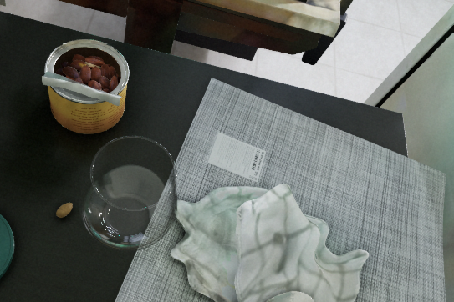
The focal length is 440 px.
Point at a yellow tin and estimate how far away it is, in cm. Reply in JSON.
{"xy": [81, 107], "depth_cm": 44.2}
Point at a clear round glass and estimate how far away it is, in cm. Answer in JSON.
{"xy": [130, 202], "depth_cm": 45.2}
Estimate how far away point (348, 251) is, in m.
0.479
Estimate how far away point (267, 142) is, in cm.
53.0
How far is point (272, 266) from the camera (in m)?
0.417
